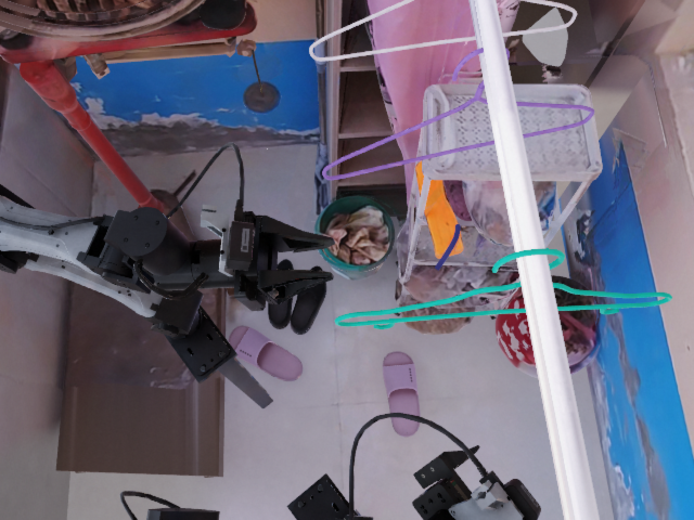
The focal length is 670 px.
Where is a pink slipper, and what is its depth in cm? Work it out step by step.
Position in the image: (290, 369)
Opposite edges: (230, 334), (301, 374)
Apparent span = √((301 − 230)² + (374 − 334)²) = 81 px
Actual span ≈ 27.3 cm
Depth = focal length × actual span ÷ apparent span = 670 × 27.3 ÷ 81 = 225.8 cm
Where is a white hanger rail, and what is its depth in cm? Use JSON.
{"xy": [561, 418], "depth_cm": 57.8}
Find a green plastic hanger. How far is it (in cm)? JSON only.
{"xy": [388, 322], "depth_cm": 83.8}
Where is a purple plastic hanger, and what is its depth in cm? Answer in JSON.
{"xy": [381, 142], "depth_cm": 89.8}
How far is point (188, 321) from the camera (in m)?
1.042
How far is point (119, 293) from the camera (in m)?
0.990
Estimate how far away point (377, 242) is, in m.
2.220
